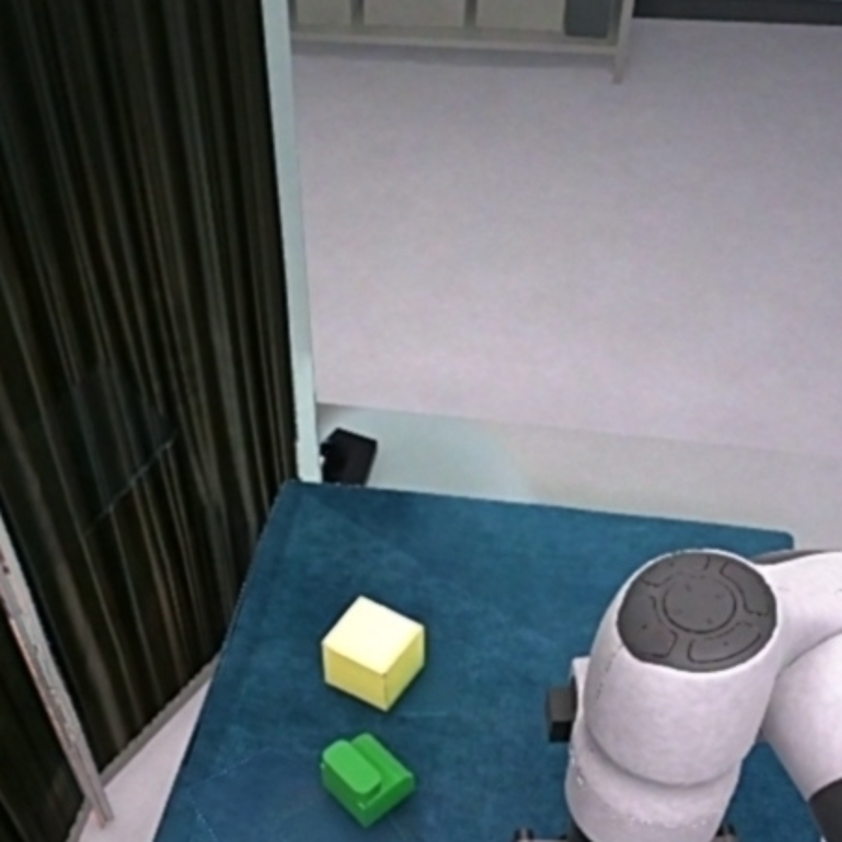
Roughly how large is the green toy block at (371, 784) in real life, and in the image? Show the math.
Physical span ≈ 8.4 cm
Edge pixels: (332, 745), (393, 806)
Apparent span = √((393 - 332)² + (806 - 745)²) = 86 px
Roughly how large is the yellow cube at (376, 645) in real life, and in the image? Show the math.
Physical span ≈ 9.5 cm
Edge pixels: (353, 694), (393, 611)
Apparent span = √((393 - 353)² + (694 - 611)²) = 92 px
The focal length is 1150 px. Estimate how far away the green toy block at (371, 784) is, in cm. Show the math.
Distance from the camera = focal length × physical span / apparent span = 1150 × 8.4 / 86 = 112.3 cm
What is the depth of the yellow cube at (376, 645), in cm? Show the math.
Distance from the camera = focal length × physical span / apparent span = 1150 × 9.5 / 92 = 118.8 cm
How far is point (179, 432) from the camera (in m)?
1.625
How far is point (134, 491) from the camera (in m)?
1.604
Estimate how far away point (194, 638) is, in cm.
191.7
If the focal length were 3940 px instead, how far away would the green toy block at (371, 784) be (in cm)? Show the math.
Distance from the camera = focal length × physical span / apparent span = 3940 × 8.4 / 86 = 384.8 cm
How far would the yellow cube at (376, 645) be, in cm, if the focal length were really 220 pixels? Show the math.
Distance from the camera = focal length × physical span / apparent span = 220 × 9.5 / 92 = 22.7 cm
